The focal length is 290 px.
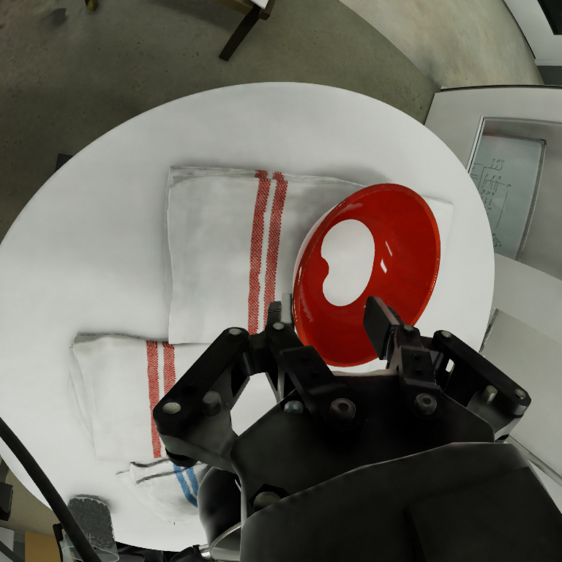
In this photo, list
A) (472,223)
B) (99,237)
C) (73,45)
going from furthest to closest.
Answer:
(73,45) → (472,223) → (99,237)

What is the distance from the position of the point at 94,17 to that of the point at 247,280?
1.01 m

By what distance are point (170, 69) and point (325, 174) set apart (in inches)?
31.06

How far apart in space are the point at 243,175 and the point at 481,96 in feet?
4.29

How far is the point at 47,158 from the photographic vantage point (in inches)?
23.50

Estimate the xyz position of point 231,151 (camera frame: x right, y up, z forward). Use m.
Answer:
(-0.037, 0.098, 0.198)

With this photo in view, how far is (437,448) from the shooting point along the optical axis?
39mm

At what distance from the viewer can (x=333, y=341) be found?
25.5 centimetres

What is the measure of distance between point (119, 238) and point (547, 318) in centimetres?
95.9

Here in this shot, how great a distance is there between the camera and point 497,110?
30.27 inches

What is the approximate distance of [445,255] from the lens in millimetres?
348

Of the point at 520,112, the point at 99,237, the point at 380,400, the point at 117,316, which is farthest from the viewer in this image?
the point at 520,112

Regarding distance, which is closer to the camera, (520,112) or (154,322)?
(154,322)

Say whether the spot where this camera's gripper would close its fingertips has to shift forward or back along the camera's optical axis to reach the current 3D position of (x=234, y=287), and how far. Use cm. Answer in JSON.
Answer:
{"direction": "forward", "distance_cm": 5.9}

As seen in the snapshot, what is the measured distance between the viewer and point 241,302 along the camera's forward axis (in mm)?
238

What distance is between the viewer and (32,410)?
0.19 m

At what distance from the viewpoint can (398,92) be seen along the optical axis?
991 millimetres

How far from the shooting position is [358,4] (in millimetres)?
762

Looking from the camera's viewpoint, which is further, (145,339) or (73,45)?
(73,45)

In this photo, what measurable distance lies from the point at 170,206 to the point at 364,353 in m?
0.21

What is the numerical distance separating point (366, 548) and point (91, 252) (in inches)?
8.89

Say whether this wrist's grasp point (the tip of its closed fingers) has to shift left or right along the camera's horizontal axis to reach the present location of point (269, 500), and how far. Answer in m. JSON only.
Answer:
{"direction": "left", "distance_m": 0.031}

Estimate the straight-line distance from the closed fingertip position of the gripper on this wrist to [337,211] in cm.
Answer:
6.3

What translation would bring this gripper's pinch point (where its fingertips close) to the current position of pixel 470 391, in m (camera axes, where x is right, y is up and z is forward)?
(0.050, -0.029, -0.077)

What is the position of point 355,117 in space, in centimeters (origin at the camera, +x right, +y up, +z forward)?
(6.8, 15.0, 22.6)

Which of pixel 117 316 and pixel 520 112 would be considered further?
pixel 520 112

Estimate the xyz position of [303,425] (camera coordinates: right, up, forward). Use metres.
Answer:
(0.006, -0.041, 0.073)
